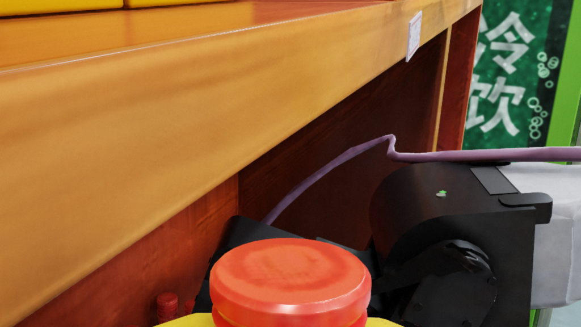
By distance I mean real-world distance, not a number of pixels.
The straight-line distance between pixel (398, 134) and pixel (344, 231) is 15.6 centimeters.
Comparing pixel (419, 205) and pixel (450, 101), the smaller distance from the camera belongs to pixel (419, 205).
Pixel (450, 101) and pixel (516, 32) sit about 61.2 centimeters from each other.
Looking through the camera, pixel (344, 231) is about 73.4 centimeters away.
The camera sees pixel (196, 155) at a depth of 12.7 centimeters.
